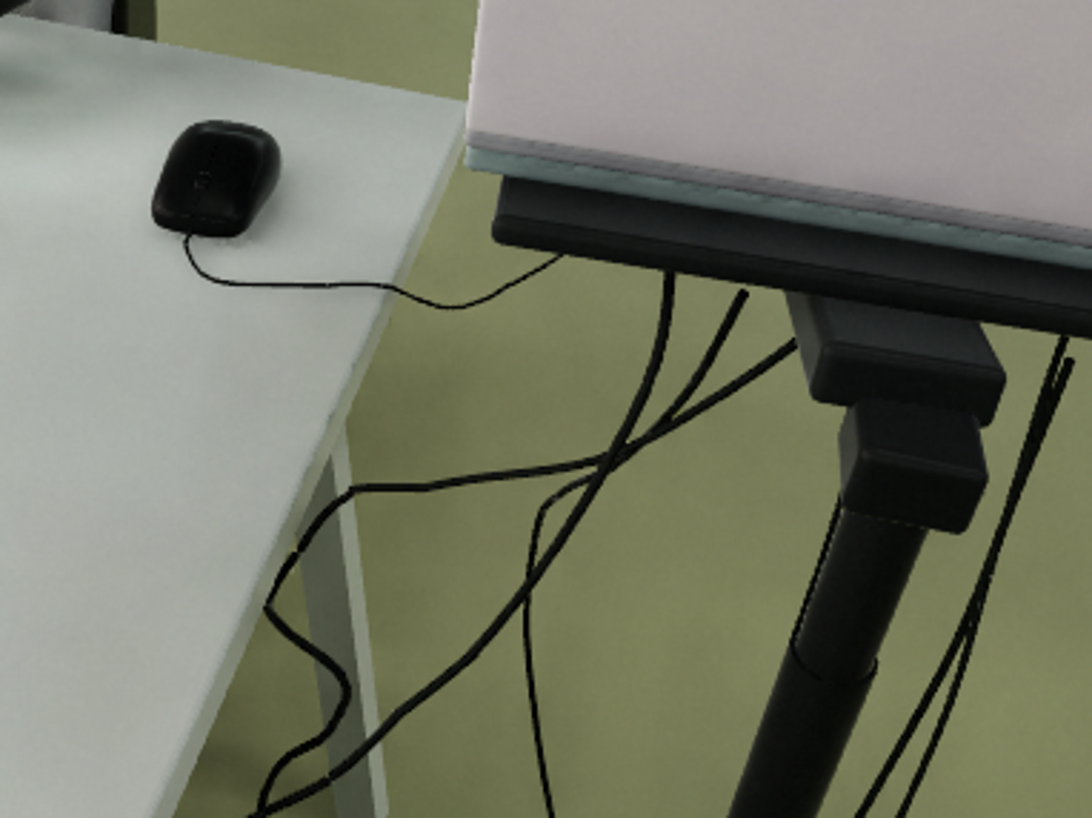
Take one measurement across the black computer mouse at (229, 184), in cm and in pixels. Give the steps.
Actual size ≈ 6.0 cm
Edge pixels: (166, 163), (268, 197)
Size in the image = √((268 − 166)² + (197 − 163)²) = 108 px
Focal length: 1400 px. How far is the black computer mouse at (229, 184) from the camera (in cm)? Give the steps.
Distance from the camera = focal length × actual size ÷ size in the image = 1400 × 6.0 ÷ 108 = 77.8 cm
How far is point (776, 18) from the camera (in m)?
0.45
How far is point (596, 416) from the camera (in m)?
1.93
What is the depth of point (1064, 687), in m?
1.62
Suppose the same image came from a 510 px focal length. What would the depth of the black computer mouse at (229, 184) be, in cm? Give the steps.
Distance from the camera = focal length × actual size ÷ size in the image = 510 × 6.0 ÷ 108 = 28.3 cm
